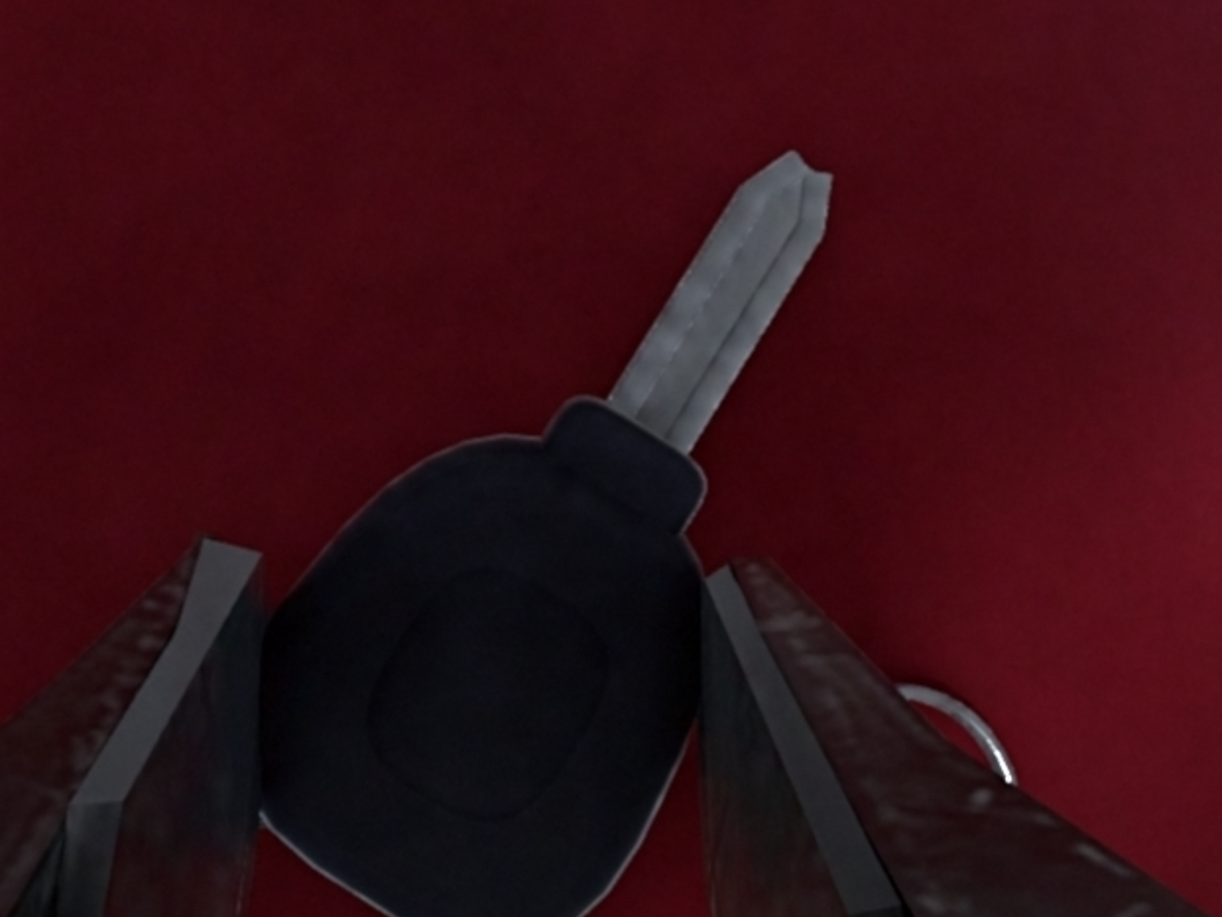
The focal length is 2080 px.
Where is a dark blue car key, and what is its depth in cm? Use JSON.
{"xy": [488, 581], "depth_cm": 14.5}
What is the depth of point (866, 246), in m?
0.191
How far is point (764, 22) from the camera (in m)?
0.191
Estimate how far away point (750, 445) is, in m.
0.190
